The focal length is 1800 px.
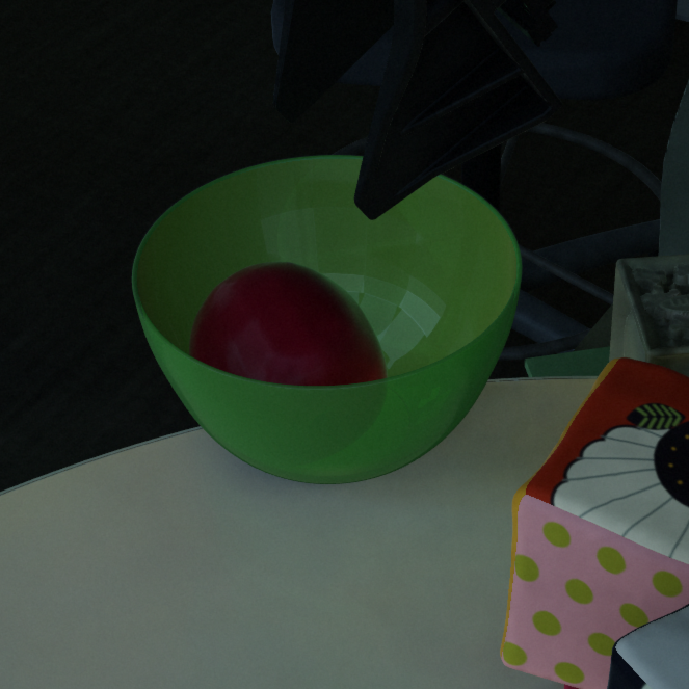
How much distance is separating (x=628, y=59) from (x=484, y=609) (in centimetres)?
123.7

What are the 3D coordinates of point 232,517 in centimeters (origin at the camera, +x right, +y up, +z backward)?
(-4.5, -6.9, -71.7)

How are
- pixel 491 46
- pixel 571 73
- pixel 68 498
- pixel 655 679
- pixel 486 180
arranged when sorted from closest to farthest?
1. pixel 655 679
2. pixel 491 46
3. pixel 68 498
4. pixel 571 73
5. pixel 486 180

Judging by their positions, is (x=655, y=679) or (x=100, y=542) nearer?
(x=655, y=679)

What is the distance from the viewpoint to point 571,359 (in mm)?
1737

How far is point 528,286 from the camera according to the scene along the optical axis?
231.8cm

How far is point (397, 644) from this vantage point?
663 mm

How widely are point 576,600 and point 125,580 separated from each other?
0.216 m

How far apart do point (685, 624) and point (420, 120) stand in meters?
0.238

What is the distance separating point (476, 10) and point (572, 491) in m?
0.170

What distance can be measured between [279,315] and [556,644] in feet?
0.624

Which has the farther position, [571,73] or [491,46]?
[571,73]

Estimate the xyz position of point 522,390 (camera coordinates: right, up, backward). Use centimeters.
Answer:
(7.6, -2.0, -76.9)

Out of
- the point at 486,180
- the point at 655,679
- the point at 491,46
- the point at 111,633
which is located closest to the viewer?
the point at 655,679

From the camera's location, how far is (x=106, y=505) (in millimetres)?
724

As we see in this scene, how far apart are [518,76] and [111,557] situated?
243 millimetres

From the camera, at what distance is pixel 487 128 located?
64.1 centimetres

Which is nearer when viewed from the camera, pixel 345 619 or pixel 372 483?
pixel 345 619

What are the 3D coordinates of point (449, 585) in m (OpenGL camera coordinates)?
(0.040, -0.092, -0.684)

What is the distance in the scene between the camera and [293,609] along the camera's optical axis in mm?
678

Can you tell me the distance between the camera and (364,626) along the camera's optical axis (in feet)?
2.199

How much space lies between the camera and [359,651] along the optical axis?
661 millimetres

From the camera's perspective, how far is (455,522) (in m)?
0.710
